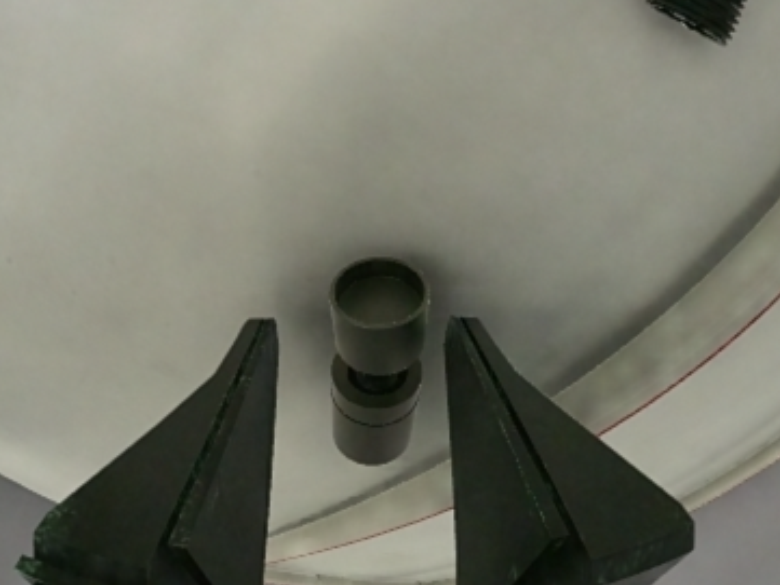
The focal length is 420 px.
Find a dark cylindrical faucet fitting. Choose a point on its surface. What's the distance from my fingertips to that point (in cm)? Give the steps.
Where the fingertips would meet: pixel (362, 364), depth ≈ 11.5 cm
Dark cylindrical faucet fitting: pixel (374, 389), depth ≈ 11.5 cm
Forward = object depth − fingertip depth = 11.5 − 11.5 = 0.0 cm
Right of the fingertips ≈ 0.4 cm
Down from the fingertips ≈ 0.8 cm
Total distance = √(forward² + right² + down²) = √(0.0² + 0.4² + 0.8²) = 0.9 cm
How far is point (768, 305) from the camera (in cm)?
8.3
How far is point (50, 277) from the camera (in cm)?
12.0
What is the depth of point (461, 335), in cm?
9.8
